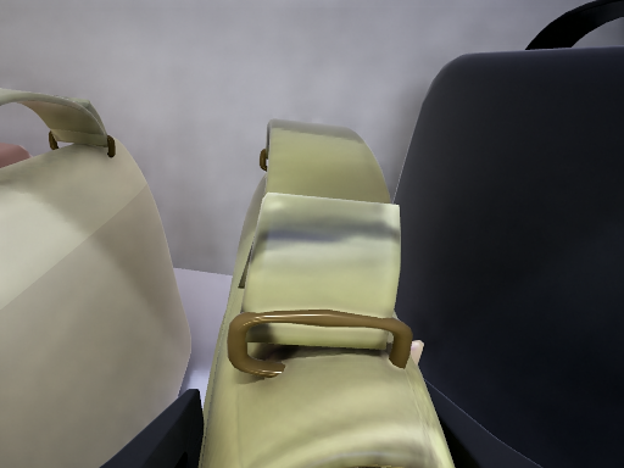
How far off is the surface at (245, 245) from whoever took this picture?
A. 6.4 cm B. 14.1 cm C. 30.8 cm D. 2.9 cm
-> B.
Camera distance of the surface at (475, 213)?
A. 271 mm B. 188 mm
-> B.
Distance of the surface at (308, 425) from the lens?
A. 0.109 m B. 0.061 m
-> B.
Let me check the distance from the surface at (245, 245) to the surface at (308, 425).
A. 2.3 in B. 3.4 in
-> B.
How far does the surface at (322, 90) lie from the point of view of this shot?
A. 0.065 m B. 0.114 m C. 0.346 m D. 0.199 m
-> C.
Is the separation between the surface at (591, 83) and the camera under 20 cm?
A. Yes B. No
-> A.
